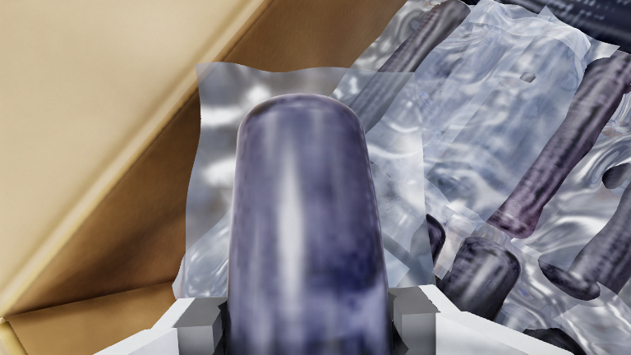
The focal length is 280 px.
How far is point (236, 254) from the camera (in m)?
0.075
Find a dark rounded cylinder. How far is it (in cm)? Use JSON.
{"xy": [292, 214], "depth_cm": 6.9}
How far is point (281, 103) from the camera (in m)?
0.077
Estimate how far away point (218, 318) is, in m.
0.071
